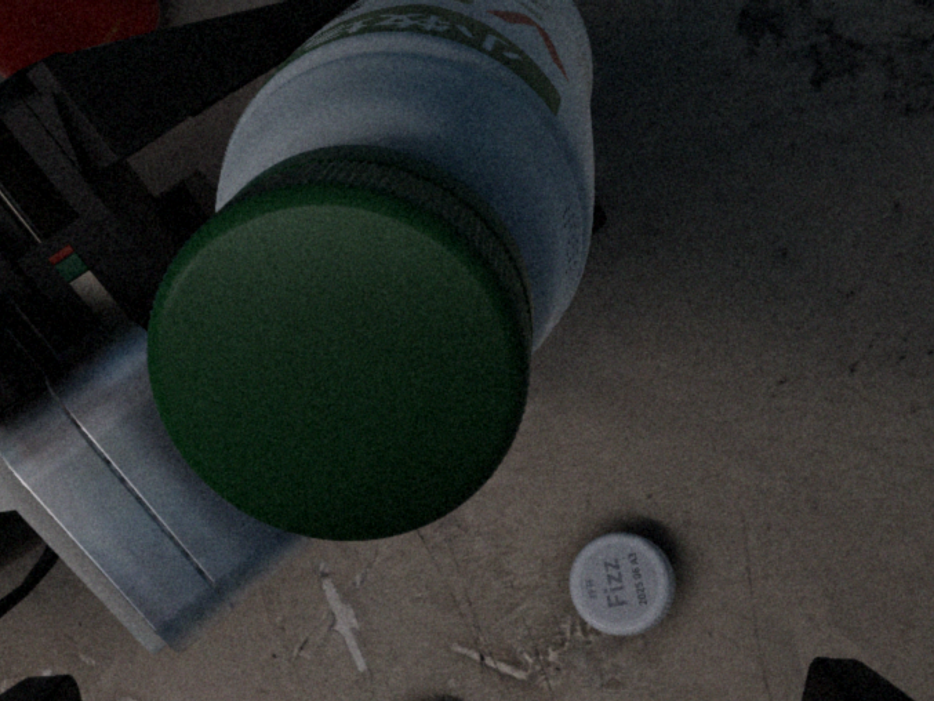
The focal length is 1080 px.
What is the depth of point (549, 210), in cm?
13.8
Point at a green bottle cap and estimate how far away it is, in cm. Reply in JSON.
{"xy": [309, 413], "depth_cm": 11.1}
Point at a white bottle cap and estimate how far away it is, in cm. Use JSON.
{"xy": [611, 589], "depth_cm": 31.6}
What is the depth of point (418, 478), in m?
0.11
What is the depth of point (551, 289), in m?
0.14
